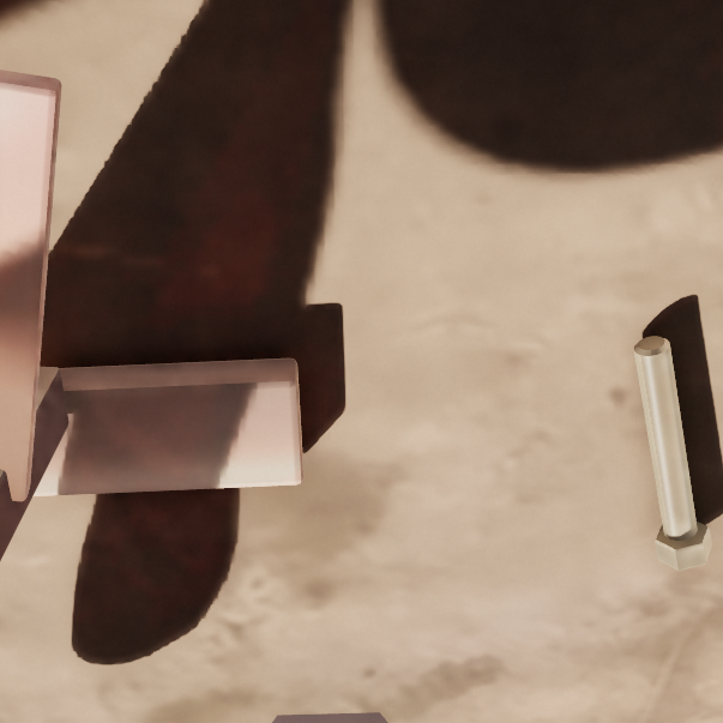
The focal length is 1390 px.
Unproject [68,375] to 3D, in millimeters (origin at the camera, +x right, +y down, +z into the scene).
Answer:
(-84, 4, 398)

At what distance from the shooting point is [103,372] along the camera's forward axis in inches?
15.70

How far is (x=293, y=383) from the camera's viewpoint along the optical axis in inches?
15.51

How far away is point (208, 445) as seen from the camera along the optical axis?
40.3cm

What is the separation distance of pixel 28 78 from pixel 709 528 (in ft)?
0.84

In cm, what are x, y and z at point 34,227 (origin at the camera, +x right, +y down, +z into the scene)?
(-7.3, -3.0, 30.9)

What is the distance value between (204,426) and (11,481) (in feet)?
0.23

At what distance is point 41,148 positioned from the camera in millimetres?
299

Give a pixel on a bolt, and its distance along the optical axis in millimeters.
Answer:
(675,496), 425 millimeters

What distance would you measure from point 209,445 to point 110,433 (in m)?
0.03

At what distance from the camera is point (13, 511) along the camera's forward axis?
13.80 inches

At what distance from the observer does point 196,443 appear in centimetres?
40.3

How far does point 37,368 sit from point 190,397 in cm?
7.0

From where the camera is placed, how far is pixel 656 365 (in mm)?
400

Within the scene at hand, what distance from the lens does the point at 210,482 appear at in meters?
0.41
